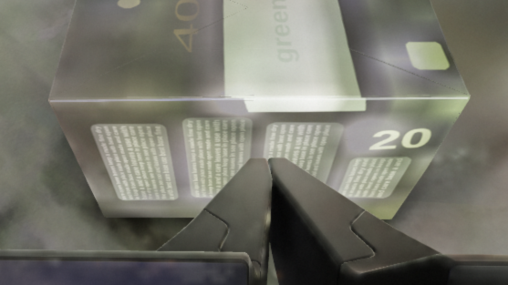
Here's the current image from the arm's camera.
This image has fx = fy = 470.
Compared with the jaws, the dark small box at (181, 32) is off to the left.
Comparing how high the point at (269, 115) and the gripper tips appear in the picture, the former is higher.
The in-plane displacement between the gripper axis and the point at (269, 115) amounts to 0.2 inches to the right and 0.0 inches up.
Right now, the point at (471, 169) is 6.3 inches from the gripper tips.
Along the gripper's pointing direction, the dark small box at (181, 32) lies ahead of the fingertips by 2.5 inches.
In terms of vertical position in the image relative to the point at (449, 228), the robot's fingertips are further up.
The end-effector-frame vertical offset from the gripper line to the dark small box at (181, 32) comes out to 0.9 inches up.
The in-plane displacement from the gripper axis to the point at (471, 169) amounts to 4.3 inches to the right and 2.0 inches down.
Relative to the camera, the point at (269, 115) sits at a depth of 5.8 inches.
